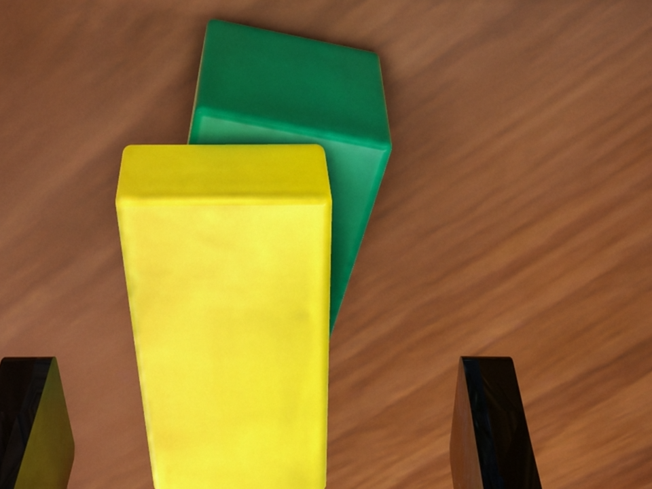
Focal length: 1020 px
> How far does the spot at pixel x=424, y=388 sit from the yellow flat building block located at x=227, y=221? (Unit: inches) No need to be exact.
4 inches
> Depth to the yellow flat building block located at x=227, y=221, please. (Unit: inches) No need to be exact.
5 inches
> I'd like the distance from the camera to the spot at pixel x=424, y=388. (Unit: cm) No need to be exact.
22 centimetres
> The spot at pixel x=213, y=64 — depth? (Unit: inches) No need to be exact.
6 inches
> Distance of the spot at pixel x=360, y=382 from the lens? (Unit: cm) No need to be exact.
22 centimetres
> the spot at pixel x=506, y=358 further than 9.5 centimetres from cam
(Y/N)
Y
